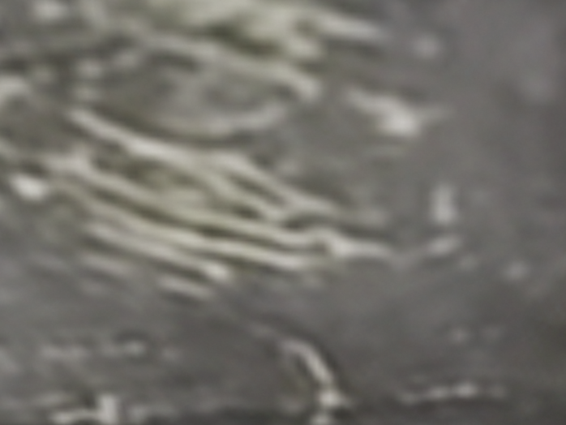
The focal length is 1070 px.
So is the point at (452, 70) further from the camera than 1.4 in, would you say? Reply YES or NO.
YES
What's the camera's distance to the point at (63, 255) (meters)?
0.092
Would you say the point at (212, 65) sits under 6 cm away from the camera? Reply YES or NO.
NO
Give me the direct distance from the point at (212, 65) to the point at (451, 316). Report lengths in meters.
0.031
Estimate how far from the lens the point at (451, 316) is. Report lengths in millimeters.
94
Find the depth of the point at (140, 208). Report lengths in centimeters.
8.8
